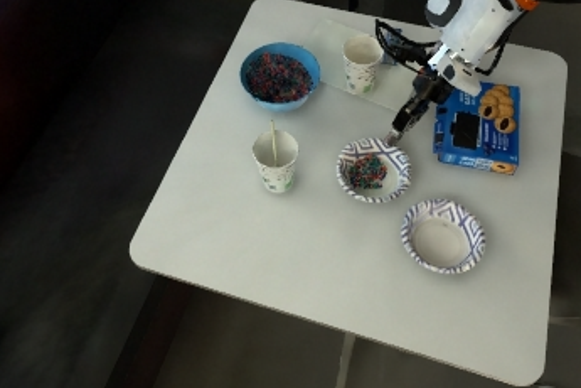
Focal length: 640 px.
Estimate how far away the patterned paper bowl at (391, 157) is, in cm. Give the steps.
Physical size: about 14.5 cm
Edges: (336, 170), (410, 170)
Size in pixels = 410 - 336 = 74 px
Distance = focal length * physical size / size in pixels = 640 * 14.5 / 74 = 125.4 cm
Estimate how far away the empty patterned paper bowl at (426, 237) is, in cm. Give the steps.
Physical size: about 15.2 cm
Edges: (400, 236), (484, 236)
Size in pixels = 484 - 400 = 84 px
Distance = focal length * physical size / size in pixels = 640 * 15.2 / 84 = 115.8 cm
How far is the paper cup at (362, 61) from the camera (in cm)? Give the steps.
Physical size: about 12.8 cm
Edges: (362, 35), (362, 94)
Size in pixels = 94 - 35 = 59 px
Distance = focal length * physical size / size in pixels = 640 * 12.8 / 59 = 138.8 cm
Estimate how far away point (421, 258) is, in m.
1.181
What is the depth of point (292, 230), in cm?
123.3
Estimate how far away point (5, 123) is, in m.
1.568
